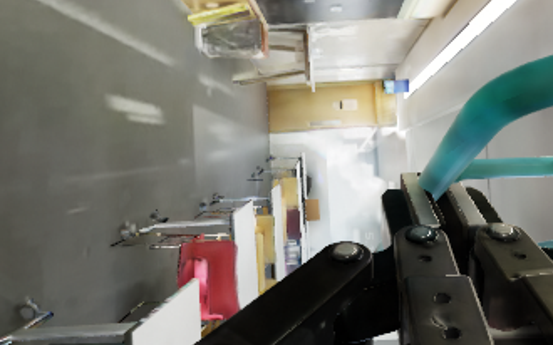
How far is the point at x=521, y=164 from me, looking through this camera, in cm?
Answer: 13.0 cm
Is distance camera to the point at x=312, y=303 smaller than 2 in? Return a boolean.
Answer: false
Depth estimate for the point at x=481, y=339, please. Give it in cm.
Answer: 7.7 cm
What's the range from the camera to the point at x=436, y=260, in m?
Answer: 0.107 m
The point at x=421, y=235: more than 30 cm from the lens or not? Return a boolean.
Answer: false
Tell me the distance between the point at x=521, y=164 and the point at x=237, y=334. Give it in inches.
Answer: 3.4 in
